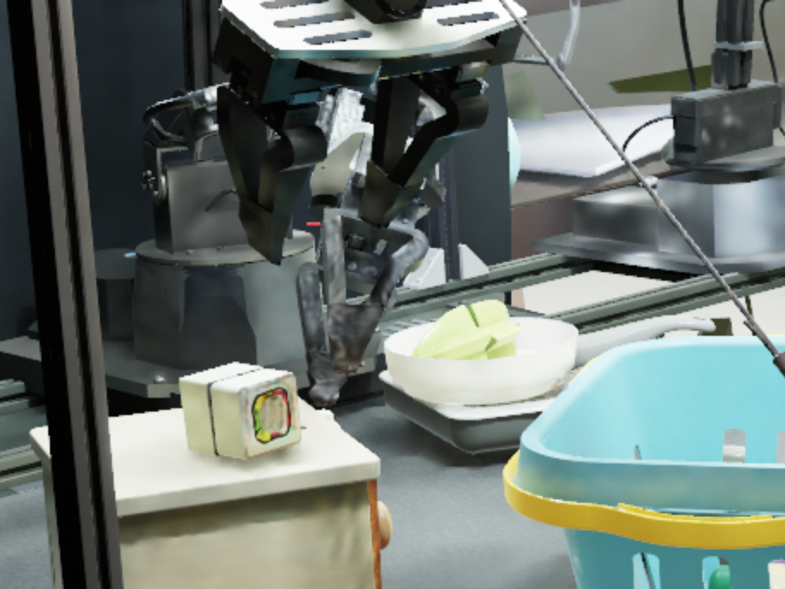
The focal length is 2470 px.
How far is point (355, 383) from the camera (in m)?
1.669
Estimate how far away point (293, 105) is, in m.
1.039
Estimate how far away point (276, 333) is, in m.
1.650
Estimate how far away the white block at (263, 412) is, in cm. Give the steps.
Actual size ≈ 4.2 cm
Opposite edges: (213, 418), (299, 409)
Size in the image = √((299 - 213)² + (418 - 409)²) = 86 px
Distance = focal length × actual size / size in the image = 2470 × 4.2 / 86 = 120.6 cm
